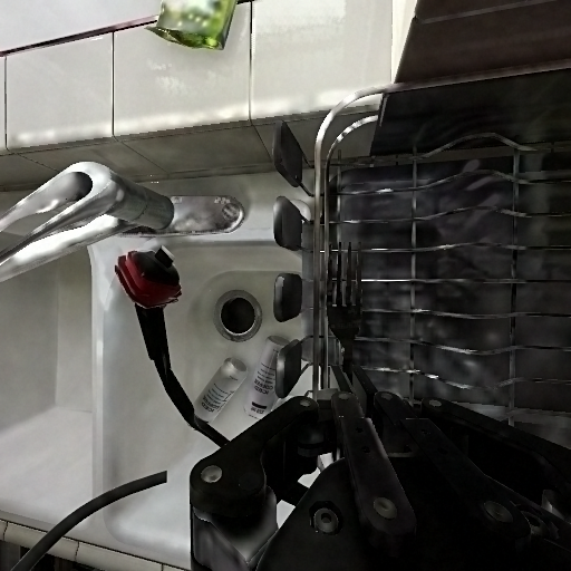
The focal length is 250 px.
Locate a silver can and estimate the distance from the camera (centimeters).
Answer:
(218, 385), 50.2 centimeters

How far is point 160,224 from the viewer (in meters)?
0.332

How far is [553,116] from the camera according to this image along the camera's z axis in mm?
205

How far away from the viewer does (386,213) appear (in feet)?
0.937

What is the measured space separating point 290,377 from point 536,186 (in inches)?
12.30

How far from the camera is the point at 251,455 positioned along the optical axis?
0.078m

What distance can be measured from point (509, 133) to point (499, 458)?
0.899 feet

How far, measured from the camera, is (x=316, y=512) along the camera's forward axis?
64mm

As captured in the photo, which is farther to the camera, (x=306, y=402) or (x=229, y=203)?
(x=229, y=203)

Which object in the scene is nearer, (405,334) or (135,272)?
(135,272)

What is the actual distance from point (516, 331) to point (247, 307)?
46.9cm

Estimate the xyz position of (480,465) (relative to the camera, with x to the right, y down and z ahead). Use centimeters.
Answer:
(7.4, 6.8, 9.5)

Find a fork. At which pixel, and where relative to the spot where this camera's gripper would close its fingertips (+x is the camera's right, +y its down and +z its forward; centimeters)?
[349, 328], offset (0.3, -3.5, -0.3)

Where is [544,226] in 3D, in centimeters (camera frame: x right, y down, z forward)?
(26.4, -6.0, 25.5)

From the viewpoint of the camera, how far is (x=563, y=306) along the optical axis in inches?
9.95

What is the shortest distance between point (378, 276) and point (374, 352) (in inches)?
3.52

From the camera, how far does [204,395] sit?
511mm

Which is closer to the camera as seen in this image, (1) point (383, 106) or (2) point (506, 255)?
(1) point (383, 106)

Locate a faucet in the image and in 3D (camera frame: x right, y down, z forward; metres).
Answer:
(205, 211), at (-0.106, -0.099, 0.332)

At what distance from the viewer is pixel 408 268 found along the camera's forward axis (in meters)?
0.281
